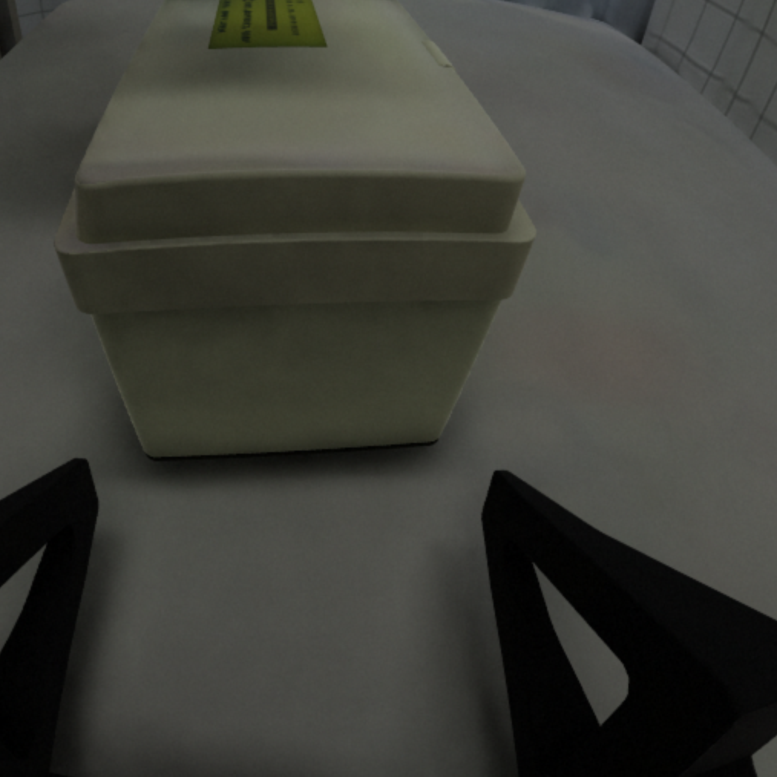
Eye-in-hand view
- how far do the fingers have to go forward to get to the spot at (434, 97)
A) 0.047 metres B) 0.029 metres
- B
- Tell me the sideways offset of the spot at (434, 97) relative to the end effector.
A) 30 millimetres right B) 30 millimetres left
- A
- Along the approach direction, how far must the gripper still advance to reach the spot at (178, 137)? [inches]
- 0.3 inches
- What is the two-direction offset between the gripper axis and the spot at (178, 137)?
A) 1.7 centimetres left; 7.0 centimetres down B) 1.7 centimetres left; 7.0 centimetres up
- B
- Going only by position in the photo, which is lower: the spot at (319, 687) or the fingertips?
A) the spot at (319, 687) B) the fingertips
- A
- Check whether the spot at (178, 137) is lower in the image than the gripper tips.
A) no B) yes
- A
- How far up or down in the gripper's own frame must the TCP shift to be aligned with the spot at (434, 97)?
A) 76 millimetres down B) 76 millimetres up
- B
